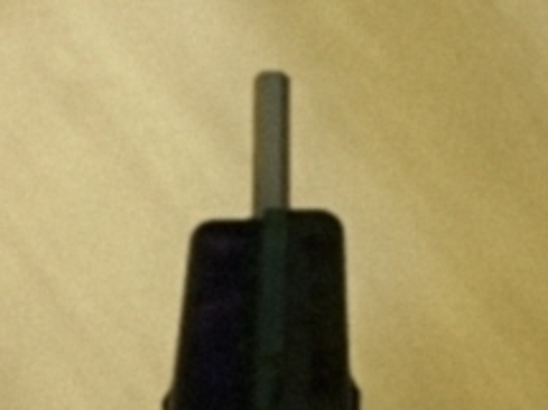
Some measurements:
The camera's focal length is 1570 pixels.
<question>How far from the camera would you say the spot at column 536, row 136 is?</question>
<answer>About 0.201 metres.</answer>
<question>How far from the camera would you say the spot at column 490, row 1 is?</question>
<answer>About 0.204 metres.</answer>
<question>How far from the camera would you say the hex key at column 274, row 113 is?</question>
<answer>About 0.142 metres.</answer>
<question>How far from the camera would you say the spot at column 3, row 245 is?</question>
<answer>About 0.201 metres.</answer>
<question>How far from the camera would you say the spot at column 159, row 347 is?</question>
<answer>About 0.198 metres.</answer>
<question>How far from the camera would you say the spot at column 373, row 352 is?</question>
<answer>About 0.197 metres.</answer>
